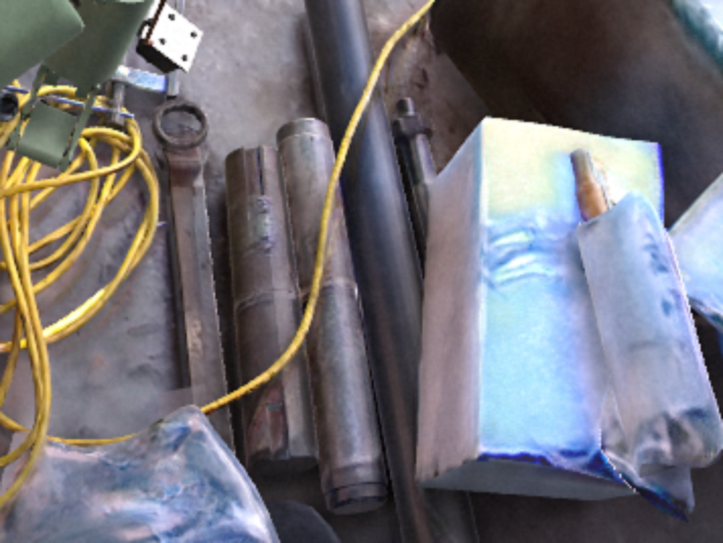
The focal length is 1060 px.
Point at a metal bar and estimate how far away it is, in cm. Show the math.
Pixel: (350, 397)
Endpoints: (306, 353), (365, 344)
Apparent size = sqrt((365 - 306)**2 + (353 - 344)**2) = 60 px
Actual size ~ 4.2 cm
Distance from the camera = focal length * actual size / apparent size = 1060 * 4.2 / 60 = 74.2 cm
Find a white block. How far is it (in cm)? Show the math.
Pixel: (527, 385)
Endpoints: (524, 493), (552, 126)
Apparent size = sqrt((552 - 524)**2 + (493 - 126)**2) = 368 px
Actual size ~ 24.2 cm
Distance from the camera = focal length * actual size / apparent size = 1060 * 24.2 / 368 = 69.7 cm
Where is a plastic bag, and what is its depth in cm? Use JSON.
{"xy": [135, 501], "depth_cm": 65.2}
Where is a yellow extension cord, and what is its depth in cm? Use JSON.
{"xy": [3, 190], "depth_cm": 74.1}
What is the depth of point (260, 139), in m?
0.86
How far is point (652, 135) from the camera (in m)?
0.81
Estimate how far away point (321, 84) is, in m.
0.87
